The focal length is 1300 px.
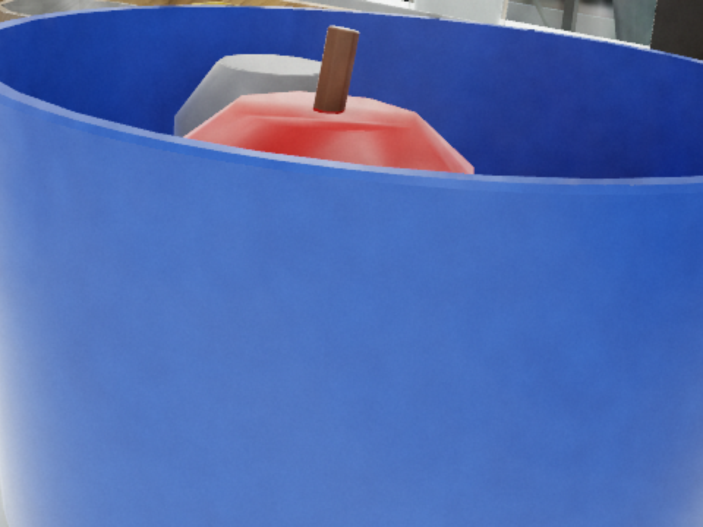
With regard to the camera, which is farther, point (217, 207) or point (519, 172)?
point (519, 172)

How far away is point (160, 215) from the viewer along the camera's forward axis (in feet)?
0.444

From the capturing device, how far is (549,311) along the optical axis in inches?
5.28

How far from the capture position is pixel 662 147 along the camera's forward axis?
22.4 centimetres

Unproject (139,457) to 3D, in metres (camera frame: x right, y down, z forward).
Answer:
(-0.024, 0.022, 0.149)

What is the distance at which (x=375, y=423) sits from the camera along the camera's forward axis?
138 mm

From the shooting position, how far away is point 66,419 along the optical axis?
6.11 inches

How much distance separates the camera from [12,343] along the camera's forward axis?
161mm

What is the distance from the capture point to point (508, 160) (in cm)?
24.4

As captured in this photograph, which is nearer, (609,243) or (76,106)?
(609,243)

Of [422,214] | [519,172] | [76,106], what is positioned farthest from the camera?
[519,172]

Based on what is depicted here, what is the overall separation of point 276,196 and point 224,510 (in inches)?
1.53

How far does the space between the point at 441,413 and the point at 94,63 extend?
0.107 metres

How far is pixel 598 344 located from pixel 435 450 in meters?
0.021

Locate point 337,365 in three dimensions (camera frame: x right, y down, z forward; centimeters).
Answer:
(-0.1, 1.1, 13.6)

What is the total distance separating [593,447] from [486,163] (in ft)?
0.357

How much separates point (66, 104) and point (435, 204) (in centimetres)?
10.2

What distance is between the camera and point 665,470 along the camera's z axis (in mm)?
151

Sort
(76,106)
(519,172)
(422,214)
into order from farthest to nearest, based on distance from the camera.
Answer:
(519,172) → (76,106) → (422,214)

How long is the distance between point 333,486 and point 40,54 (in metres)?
0.096

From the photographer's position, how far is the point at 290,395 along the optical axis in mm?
138

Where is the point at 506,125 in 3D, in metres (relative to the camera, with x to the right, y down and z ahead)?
(0.029, -0.026, 0.243)

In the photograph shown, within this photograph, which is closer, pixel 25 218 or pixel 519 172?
pixel 25 218
